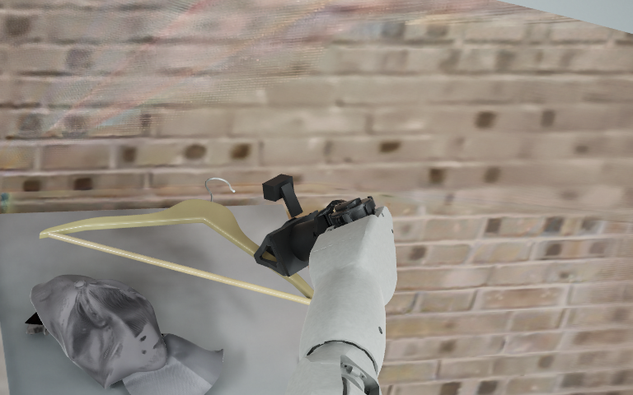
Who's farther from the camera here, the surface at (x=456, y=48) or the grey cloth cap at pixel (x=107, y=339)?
The surface at (x=456, y=48)

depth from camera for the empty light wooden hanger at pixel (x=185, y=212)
About 7.3 ft

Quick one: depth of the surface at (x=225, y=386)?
About 6.8 ft

